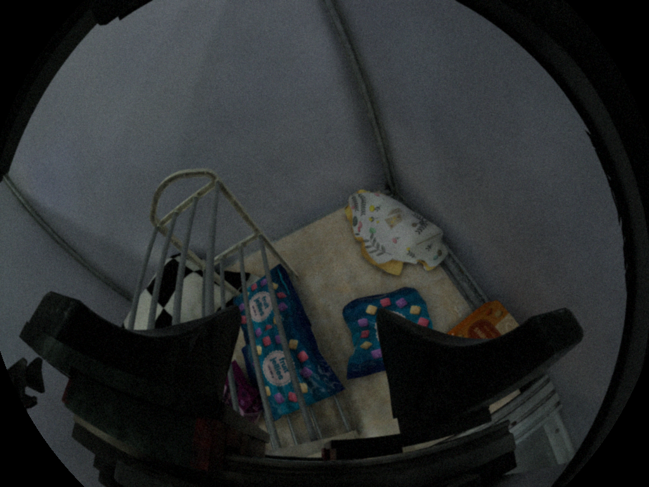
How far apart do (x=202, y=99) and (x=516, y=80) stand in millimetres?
632

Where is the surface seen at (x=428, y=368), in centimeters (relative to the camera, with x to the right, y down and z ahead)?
(4.1, 4.9, 7.8)

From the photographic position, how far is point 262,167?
0.64m

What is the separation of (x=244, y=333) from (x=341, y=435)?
34.9cm

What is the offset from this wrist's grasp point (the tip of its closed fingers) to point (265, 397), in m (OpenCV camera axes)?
(-0.074, 0.187, 0.147)

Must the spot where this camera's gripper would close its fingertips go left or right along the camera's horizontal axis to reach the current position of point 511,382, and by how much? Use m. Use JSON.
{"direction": "right", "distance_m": 0.056}

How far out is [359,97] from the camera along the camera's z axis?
22.53 inches

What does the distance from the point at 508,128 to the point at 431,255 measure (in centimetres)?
36.8

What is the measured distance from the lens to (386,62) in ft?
1.26

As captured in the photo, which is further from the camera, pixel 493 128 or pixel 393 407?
pixel 493 128

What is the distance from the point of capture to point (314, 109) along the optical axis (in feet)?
1.86

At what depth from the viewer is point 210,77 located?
0.43m

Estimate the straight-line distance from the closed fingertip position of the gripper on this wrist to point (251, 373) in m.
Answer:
0.44

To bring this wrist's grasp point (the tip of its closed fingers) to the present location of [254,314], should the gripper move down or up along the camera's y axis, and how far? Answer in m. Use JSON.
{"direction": "down", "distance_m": 0.138}

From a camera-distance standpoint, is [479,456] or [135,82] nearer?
[479,456]

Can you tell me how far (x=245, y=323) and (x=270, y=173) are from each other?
0.43m

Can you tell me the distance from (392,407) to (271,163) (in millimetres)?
656

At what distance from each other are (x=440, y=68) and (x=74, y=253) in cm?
125.2

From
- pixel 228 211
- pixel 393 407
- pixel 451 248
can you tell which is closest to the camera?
pixel 393 407

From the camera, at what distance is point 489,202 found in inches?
12.98

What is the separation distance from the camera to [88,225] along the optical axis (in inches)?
21.20

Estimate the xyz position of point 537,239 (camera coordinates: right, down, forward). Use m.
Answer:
(0.304, -0.006, 0.239)

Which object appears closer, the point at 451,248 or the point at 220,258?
the point at 220,258

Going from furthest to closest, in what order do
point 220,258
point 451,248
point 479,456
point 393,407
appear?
point 451,248
point 220,258
point 393,407
point 479,456

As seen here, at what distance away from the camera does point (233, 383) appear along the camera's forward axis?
316 millimetres

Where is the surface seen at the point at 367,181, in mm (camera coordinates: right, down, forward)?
(148, -210, 775)

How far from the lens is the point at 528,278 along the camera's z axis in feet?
0.94
